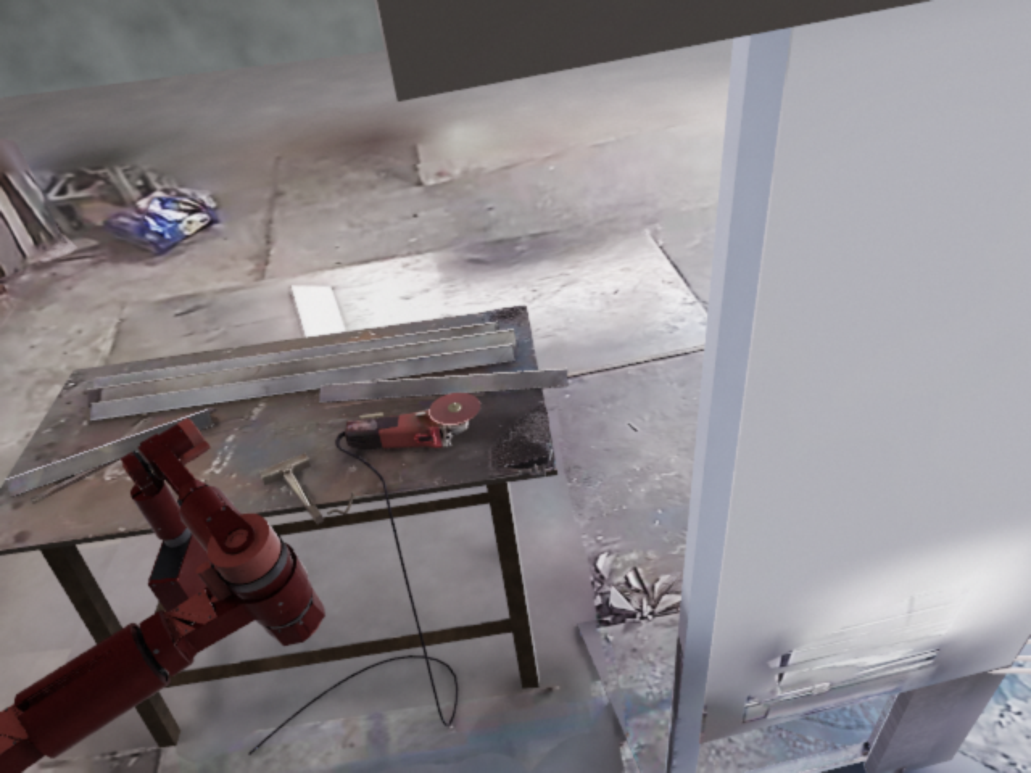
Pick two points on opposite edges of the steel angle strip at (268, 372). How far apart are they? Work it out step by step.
True span: about 102.5 cm
Edge pixels: (88, 398), (515, 338)
Span in the image = sqrt((515 - 88)^2 + (398 - 338)^2) = 431 px
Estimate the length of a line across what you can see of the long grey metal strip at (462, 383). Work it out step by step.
True span: about 56.2 cm
Edge pixels: (320, 393), (566, 377)
Span in the image = sqrt((566 - 320)^2 + (393 - 377)^2) = 247 px
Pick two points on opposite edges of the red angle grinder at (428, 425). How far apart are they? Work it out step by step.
True span: about 27.7 cm
Edge pixels: (351, 446), (478, 412)
Span in the image = sqrt((478 - 351)^2 + (446 - 412)^2) = 131 px
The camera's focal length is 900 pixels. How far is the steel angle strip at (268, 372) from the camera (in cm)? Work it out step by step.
Distance from the camera = focal length * true span / span in the image = 900 * 102.5 / 431 = 214.0 cm
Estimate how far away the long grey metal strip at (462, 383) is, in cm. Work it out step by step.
Distance from the camera = focal length * true span / span in the image = 900 * 56.2 / 247 = 204.8 cm
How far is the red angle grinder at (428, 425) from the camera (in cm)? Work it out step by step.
Distance from the camera = focal length * true span / span in the image = 900 * 27.7 / 131 = 190.3 cm
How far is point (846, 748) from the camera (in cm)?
201.5
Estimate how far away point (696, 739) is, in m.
1.725
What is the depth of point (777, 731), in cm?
210.9
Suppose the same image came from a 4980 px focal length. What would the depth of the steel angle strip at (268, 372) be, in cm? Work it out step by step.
Distance from the camera = focal length * true span / span in the image = 4980 * 102.5 / 431 = 1184.3 cm
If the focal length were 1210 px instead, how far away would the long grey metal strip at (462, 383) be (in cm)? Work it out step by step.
Distance from the camera = focal length * true span / span in the image = 1210 * 56.2 / 247 = 275.3 cm
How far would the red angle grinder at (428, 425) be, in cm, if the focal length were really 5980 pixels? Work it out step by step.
Distance from the camera = focal length * true span / span in the image = 5980 * 27.7 / 131 = 1264.5 cm
